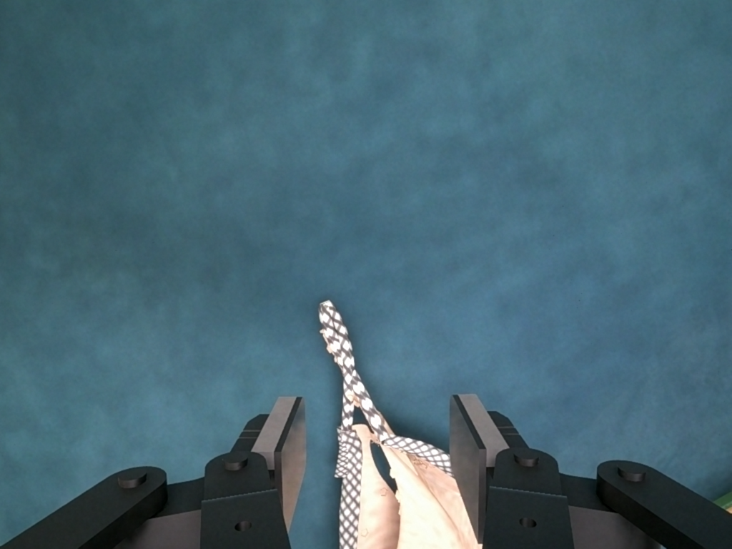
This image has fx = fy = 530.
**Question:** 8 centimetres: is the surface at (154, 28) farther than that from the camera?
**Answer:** Yes

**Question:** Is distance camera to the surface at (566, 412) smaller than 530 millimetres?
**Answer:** Yes

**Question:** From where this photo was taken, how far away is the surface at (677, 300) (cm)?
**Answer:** Approx. 20.9 centimetres

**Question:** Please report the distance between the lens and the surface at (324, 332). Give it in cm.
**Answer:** Approx. 20.3 centimetres

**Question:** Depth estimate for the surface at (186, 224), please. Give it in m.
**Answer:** Approx. 0.200 metres

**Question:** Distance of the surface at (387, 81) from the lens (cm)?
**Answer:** Approx. 19.2 centimetres

